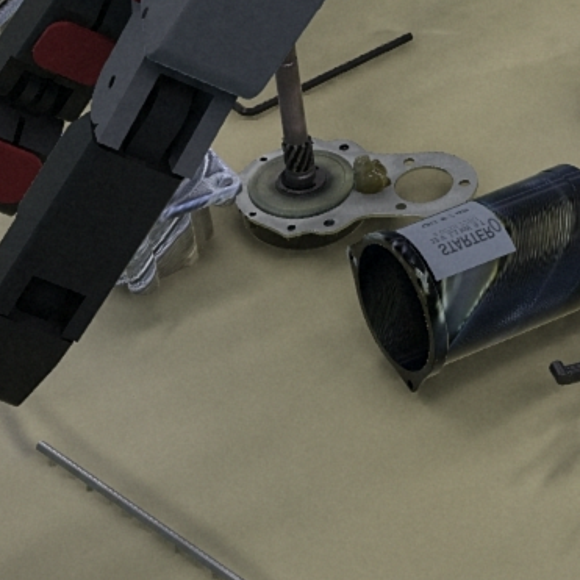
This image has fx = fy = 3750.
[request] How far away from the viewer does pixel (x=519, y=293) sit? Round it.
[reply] Roughly 1.7 m.
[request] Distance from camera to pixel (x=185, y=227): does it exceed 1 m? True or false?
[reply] True.
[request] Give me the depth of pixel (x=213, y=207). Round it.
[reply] 1.9 m, roughly.
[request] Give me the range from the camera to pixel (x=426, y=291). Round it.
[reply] That's 1.7 m.
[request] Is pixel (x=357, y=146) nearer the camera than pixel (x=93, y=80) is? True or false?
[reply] False.
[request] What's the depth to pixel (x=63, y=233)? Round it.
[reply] About 1.5 m from the camera.
